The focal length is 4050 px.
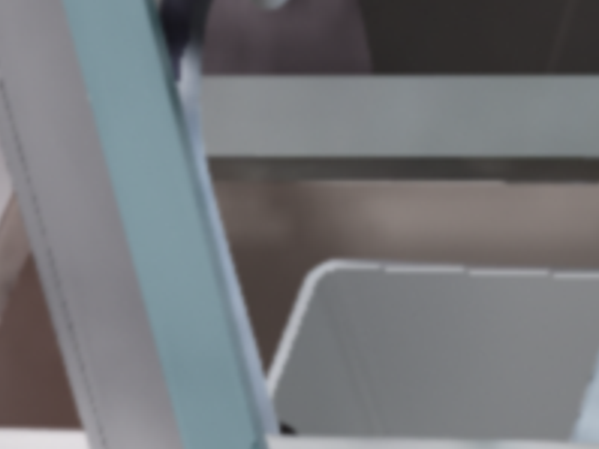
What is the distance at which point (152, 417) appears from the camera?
153.3 cm

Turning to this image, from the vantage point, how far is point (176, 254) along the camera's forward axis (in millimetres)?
1440

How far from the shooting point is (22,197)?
1.472 m

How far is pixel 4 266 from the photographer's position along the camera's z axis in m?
2.242

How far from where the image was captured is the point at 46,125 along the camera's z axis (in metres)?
1.449

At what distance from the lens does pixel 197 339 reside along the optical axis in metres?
1.465

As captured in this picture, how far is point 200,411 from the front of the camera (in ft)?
4.884

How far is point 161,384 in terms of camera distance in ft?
4.990
